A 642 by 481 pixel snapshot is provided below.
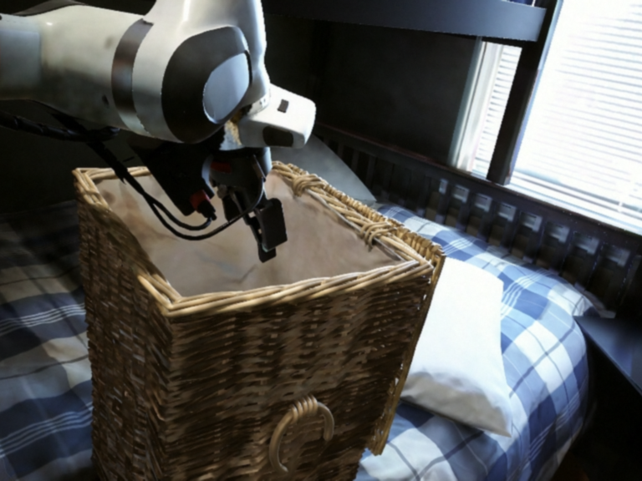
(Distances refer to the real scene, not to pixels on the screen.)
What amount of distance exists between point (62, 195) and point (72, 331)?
967 millimetres

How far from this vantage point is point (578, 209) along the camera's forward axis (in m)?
1.832

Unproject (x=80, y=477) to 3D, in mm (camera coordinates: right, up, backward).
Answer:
(-386, -381, -851)

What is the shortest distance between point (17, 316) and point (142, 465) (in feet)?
2.295

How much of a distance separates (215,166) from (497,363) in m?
0.852

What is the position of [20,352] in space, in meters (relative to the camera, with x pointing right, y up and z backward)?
(-0.614, -0.230, -1.082)

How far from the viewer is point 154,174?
0.527 metres

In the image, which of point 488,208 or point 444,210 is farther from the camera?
point 444,210

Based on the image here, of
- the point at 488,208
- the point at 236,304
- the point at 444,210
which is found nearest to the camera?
the point at 236,304

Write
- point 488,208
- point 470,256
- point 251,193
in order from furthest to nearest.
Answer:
point 488,208 → point 470,256 → point 251,193

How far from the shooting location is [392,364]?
2.160ft

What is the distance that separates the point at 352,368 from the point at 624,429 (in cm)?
109.2

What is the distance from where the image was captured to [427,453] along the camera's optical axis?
3.297 ft

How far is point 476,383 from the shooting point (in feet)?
3.597

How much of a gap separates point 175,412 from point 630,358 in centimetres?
138.2

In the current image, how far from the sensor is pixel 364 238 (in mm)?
681

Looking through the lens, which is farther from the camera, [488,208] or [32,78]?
[488,208]

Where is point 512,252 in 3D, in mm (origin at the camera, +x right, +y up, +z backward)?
(772, -49, -2114)

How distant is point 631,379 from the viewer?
1.364 metres

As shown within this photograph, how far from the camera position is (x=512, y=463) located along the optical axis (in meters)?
1.130

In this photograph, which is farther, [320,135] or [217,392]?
[320,135]

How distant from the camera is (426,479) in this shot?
961 mm

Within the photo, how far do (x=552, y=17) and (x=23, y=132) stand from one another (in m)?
1.805
